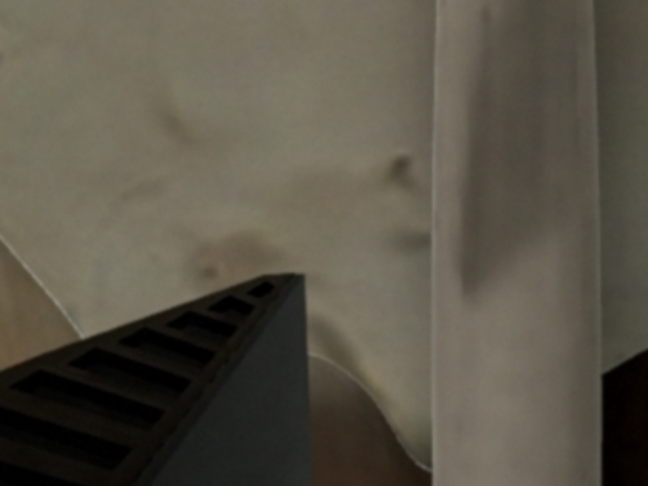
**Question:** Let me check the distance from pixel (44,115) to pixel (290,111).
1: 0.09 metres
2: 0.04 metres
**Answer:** 2

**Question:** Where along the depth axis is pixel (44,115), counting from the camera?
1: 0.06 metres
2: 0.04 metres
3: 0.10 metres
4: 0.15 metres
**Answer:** 4

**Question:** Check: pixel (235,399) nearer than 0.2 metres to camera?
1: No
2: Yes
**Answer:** 2

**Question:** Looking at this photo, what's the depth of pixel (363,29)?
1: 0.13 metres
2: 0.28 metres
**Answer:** 1

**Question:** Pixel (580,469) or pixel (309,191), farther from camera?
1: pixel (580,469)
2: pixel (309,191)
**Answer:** 2

